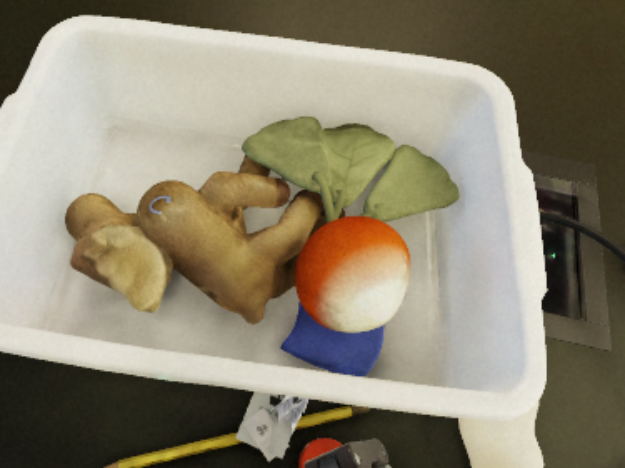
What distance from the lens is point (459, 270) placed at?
0.410 m

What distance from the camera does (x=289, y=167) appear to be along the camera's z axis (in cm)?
40.4

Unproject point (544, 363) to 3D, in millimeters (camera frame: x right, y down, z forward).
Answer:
(130, 74, 306)

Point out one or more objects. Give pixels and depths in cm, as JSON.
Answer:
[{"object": "yellow pencil", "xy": [199, 448], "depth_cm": 34.7}, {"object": "brown plush toy", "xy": [239, 282], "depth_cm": 35.3}, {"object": "radish toy", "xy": [364, 272], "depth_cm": 32.8}]

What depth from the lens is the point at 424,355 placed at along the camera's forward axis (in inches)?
15.85

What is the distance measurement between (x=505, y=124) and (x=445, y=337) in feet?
0.535

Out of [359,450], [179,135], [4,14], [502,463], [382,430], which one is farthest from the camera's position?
[4,14]

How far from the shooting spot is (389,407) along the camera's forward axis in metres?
0.289

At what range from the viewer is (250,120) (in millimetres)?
457

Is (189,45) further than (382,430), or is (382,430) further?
(189,45)

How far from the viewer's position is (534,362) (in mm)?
305

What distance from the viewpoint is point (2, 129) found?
336 millimetres

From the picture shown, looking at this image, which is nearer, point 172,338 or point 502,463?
point 502,463

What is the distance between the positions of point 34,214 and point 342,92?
0.258 m

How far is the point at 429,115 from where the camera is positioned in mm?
445

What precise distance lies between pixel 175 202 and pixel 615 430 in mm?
365

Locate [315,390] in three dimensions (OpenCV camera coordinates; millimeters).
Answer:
(1, 86, 283)

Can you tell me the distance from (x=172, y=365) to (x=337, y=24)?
44.3 cm
